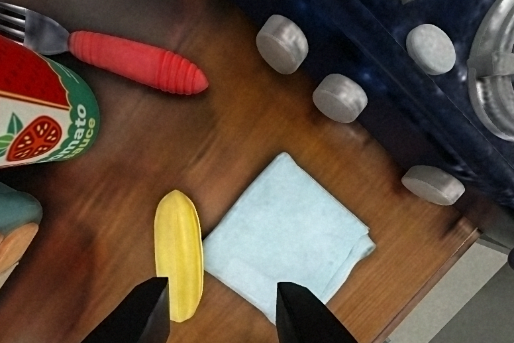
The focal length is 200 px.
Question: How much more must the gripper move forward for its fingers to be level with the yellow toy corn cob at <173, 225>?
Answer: 3.2 centimeters

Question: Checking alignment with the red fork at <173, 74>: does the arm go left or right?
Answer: left

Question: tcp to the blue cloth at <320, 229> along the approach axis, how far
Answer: 6.1 centimeters

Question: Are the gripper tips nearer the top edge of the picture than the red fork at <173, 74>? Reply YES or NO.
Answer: NO

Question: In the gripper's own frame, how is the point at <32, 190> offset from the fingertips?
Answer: left: 13.1 centimeters, up: 3.5 centimeters and forward: 5.4 centimeters

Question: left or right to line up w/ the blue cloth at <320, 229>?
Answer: right

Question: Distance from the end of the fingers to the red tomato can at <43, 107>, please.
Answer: 11.6 centimeters

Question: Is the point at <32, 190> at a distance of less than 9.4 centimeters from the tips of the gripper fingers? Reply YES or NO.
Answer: NO

